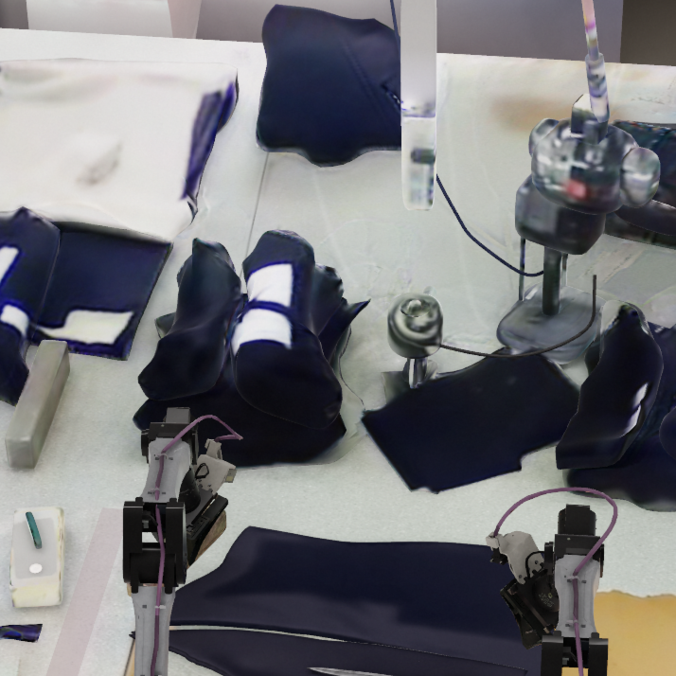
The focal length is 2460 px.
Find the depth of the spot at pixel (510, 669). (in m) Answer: 3.93 meters
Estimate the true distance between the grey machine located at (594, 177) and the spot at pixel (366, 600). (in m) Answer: 0.85 meters
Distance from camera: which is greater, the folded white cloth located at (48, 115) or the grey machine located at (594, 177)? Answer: The folded white cloth
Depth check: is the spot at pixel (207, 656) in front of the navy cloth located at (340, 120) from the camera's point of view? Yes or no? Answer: Yes
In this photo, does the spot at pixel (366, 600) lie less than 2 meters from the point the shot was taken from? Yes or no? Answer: No
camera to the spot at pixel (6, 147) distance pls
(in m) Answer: 4.95 meters
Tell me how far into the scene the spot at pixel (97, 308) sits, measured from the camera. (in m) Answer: 4.65 meters
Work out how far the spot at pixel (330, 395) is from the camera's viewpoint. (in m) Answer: 4.25 meters
